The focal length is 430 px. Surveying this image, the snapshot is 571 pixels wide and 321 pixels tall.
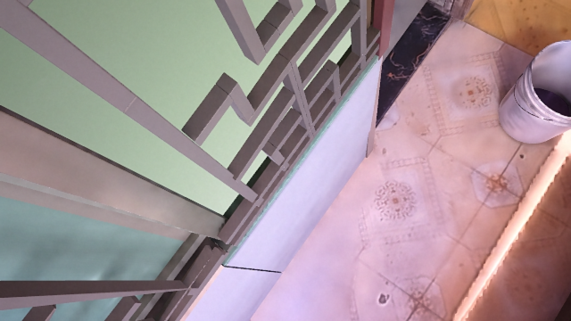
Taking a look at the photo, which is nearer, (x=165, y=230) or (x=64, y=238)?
(x=64, y=238)

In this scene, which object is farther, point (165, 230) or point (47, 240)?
point (165, 230)

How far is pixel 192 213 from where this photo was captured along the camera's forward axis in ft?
2.346

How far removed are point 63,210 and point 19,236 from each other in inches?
2.11

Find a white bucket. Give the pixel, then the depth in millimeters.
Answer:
(525, 124), 1668 millimeters

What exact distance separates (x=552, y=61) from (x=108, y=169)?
176.9 centimetres

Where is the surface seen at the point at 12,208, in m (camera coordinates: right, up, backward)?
(-0.285, -0.050, -0.446)

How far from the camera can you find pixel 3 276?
0.493 m

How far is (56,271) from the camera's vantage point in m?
0.576

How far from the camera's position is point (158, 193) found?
0.584m

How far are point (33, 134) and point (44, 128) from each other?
0.80 inches

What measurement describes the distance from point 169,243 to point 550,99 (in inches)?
67.21

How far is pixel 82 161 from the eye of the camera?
0.425 meters

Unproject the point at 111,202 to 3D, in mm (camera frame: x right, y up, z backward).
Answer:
(-207, -50, -505)

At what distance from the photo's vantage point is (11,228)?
460mm

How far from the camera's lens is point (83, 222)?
563 mm

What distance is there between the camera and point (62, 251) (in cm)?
56.2

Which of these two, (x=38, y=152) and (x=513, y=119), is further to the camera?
(x=513, y=119)
